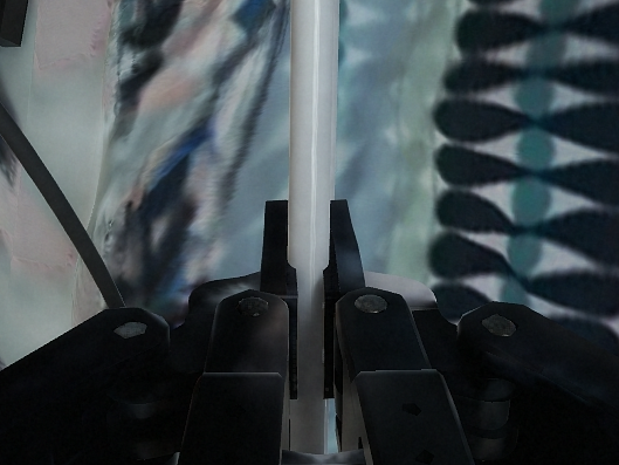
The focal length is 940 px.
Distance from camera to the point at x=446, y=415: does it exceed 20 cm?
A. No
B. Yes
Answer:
A
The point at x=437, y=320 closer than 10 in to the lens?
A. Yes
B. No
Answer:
A
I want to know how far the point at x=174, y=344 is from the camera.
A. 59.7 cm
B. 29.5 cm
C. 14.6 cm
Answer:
C
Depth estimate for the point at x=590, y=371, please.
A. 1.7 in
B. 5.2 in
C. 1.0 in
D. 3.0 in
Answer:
B
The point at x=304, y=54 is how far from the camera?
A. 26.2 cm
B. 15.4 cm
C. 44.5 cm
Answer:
B
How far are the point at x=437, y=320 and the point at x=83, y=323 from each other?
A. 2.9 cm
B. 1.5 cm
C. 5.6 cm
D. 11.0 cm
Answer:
C
